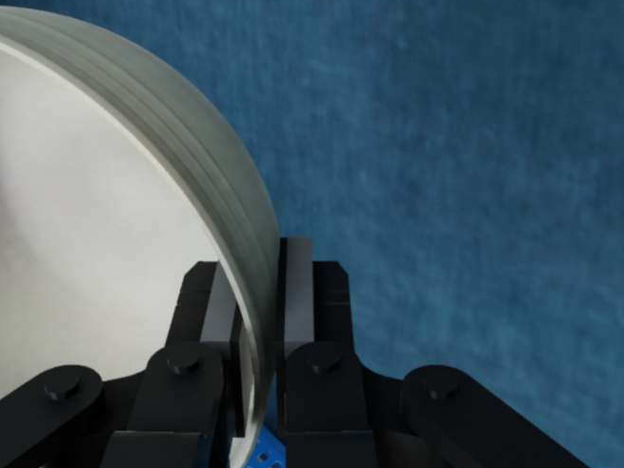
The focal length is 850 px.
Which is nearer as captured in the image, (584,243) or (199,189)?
(199,189)

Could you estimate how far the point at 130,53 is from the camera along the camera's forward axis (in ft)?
0.505

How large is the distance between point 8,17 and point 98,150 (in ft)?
0.205

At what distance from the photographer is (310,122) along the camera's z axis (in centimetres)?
32.7

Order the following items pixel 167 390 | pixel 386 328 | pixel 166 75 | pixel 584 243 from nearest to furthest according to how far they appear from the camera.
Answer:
pixel 167 390, pixel 166 75, pixel 584 243, pixel 386 328

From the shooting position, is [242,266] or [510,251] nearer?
[242,266]

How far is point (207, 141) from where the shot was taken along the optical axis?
15.0cm

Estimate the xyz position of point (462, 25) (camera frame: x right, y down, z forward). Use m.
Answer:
(0.048, -0.066, 0.271)

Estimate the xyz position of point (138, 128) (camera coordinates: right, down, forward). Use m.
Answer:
(-0.027, -0.017, 0.133)

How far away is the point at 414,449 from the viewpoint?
0.427ft

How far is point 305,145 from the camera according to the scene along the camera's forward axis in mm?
334

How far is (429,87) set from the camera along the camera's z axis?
288mm

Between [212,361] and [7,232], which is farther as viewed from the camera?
[7,232]

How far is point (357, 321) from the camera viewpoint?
359mm

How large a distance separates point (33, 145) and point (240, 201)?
81mm

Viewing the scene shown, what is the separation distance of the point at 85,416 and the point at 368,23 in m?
0.199

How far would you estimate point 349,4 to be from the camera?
29.3 centimetres

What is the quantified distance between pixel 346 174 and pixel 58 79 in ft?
0.663

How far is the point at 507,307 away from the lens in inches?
12.14

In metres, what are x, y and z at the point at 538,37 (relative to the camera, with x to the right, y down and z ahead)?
(0.069, -0.059, 0.258)

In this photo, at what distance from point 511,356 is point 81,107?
0.191 metres

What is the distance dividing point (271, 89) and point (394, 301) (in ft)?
0.320

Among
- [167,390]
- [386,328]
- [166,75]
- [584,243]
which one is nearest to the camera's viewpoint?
[167,390]
